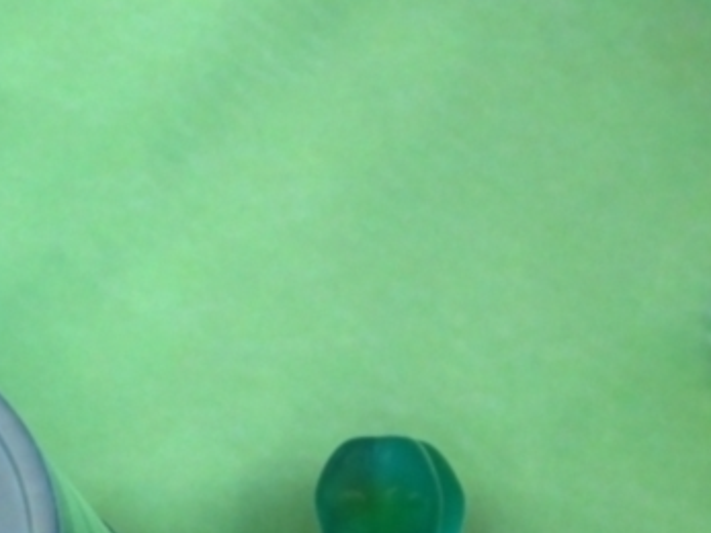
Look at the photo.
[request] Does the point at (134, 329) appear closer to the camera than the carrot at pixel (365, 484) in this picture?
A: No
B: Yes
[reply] A
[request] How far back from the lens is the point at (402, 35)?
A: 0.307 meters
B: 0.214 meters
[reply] B
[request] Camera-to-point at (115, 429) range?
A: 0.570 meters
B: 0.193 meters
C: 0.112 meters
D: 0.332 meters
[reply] B
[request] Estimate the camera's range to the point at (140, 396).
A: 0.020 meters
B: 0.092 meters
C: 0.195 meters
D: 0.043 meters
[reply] C
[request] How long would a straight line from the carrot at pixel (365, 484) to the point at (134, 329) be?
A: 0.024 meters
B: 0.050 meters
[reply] B
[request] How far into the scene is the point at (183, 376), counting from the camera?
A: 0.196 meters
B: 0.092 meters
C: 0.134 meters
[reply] A
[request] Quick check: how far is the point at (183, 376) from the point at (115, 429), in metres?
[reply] 0.011 meters
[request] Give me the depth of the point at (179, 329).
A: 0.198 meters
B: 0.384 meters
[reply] A
